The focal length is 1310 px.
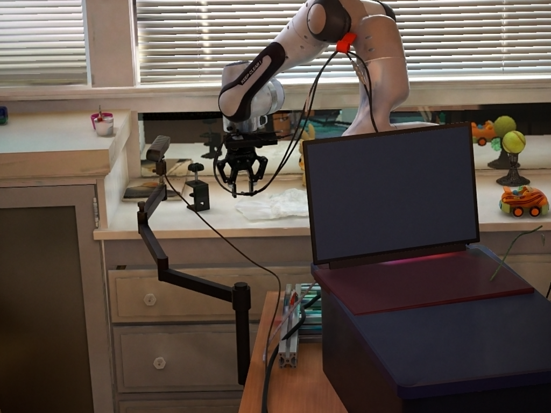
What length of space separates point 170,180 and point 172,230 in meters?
0.409

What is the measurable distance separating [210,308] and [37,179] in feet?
1.807

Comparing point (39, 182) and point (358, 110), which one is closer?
point (358, 110)

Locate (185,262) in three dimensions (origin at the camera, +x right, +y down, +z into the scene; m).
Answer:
(-0.234, 0.146, 3.389)

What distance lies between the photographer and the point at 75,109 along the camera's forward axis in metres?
3.718

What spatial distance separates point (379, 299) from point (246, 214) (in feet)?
3.472

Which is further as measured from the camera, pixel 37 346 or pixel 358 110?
pixel 37 346

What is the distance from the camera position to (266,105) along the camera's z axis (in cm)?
325.1

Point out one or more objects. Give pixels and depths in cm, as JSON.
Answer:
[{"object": "black clamp", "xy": [199, 194], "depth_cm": 347.1}, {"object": "drawer", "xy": [153, 351], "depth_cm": 345.0}, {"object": "thick cable", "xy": [266, 381], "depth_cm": 259.0}, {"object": "tennis ball", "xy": [510, 139], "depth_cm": 359.8}, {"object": "white wrinkled sheet", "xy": [272, 209], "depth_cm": 346.5}, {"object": "dark candle holder", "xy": [511, 182], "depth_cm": 362.4}]

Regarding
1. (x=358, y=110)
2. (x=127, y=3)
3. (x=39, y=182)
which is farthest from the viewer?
(x=127, y=3)

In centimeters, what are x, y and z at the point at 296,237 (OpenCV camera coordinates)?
(5.3, 8.0, 336.3)

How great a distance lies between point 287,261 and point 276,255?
3.0 cm

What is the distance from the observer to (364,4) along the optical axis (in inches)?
116.71

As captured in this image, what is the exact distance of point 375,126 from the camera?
2.773 meters

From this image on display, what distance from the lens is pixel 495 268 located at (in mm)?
2532

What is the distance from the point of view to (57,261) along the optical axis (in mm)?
3407

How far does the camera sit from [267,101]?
10.651ft

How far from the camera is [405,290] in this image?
244.5cm
